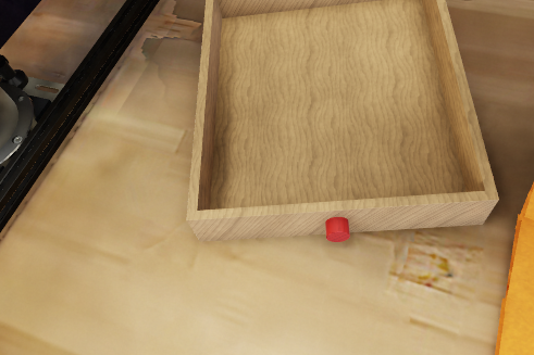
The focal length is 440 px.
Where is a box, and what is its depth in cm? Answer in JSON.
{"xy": [361, 96], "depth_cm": 40.9}
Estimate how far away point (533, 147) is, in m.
0.37
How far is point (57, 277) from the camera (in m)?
0.37
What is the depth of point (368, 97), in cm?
40.8
